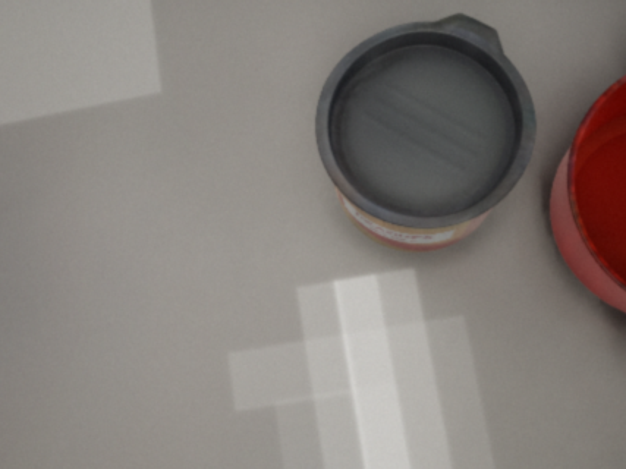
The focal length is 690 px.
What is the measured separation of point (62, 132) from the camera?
295 millimetres

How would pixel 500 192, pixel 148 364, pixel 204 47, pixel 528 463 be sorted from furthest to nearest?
pixel 204 47 → pixel 148 364 → pixel 528 463 → pixel 500 192

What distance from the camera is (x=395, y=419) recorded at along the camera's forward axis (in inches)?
10.18

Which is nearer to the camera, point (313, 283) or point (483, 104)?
point (483, 104)

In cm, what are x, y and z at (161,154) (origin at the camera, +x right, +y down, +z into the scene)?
(-6.3, -3.3, 28.8)

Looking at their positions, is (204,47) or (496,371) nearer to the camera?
(496,371)

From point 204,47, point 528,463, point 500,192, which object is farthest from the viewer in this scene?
point 204,47

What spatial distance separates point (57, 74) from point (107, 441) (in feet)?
0.516

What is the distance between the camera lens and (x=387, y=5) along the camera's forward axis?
28.9cm

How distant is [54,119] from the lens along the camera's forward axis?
0.296 metres

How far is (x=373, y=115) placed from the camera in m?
0.229

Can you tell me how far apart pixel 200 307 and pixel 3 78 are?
13.7 cm

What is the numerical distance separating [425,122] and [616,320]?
10.5 cm

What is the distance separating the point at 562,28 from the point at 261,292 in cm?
15.9

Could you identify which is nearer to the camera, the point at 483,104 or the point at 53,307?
the point at 483,104

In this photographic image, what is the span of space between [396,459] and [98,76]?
19.9 centimetres

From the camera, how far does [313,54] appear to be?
0.289m

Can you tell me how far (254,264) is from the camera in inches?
10.83

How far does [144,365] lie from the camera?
272 millimetres

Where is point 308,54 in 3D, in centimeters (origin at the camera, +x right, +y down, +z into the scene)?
(-0.2, -7.5, 28.9)

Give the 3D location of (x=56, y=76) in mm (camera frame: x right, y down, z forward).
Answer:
(-112, -69, 300)

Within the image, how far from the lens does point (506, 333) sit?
260mm

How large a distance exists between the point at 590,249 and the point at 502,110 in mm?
52
